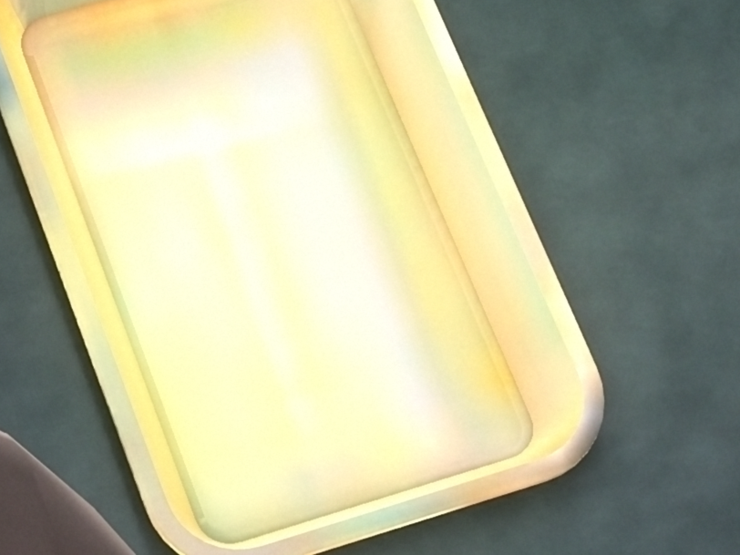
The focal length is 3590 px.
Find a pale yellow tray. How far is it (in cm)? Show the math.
Location: (337, 198)
Opposite edges: (64, 287), (491, 131)
Apparent size = √((491 - 64)² + (287 - 131)²) = 455 px
Actual size ≈ 12.3 cm
Depth = focal length × actual size / apparent size = 3590 × 12.3 / 455 = 97.0 cm
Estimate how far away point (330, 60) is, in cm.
99.7
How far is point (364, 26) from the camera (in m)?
1.000
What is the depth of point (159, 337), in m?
0.955
